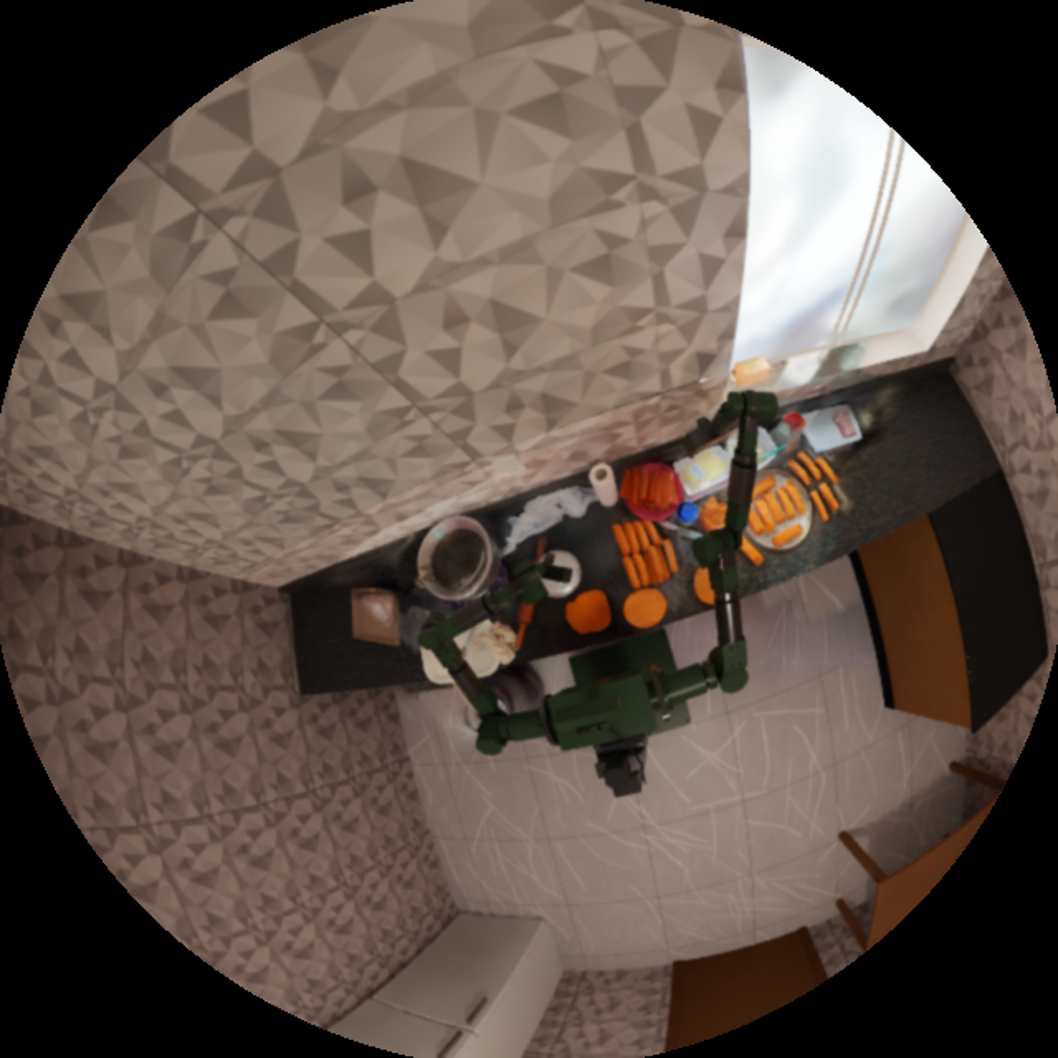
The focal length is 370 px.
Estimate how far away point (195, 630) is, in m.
1.159
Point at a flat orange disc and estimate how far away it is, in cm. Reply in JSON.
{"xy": [638, 610], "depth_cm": 121.3}
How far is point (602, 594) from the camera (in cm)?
126.8
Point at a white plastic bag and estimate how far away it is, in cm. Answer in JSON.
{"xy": [552, 503], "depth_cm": 137.4}
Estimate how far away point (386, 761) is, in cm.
197.9
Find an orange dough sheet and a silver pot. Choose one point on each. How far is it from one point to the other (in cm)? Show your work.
Orange dough sheet: at (584, 609), depth ≈ 127.4 cm
Silver pot: at (462, 561), depth ≈ 139.3 cm
Offset across the image ≈ 47.4 cm
Depth offset = 139.3 − 127.4 = 11.9 cm
Distance = √(offset across the image² + depth offset²) = √(47.4² + 11.9²) = 48.9 cm
